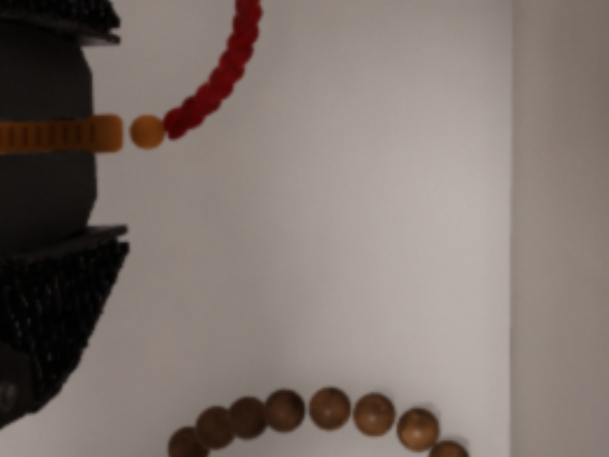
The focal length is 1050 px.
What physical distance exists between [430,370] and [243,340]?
0.043m

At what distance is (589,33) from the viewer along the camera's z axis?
0.158 metres

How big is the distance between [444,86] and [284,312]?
6.3 centimetres

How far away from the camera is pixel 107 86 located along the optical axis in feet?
0.802

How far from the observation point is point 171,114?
198 mm

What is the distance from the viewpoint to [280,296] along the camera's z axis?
24.3cm

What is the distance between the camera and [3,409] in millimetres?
152

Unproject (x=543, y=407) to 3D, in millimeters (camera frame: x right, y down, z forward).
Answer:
(44, 32, 193)

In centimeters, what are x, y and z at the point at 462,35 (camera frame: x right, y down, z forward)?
(3.5, -4.3, 23.0)

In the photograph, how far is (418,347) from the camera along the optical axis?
9.39 inches

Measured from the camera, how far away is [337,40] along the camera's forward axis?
234 millimetres

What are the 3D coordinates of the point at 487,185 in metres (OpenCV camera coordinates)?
(0.041, -0.010, 0.232)

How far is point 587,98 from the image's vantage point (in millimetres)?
160

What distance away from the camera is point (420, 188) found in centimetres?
23.5

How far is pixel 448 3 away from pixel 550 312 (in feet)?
0.256
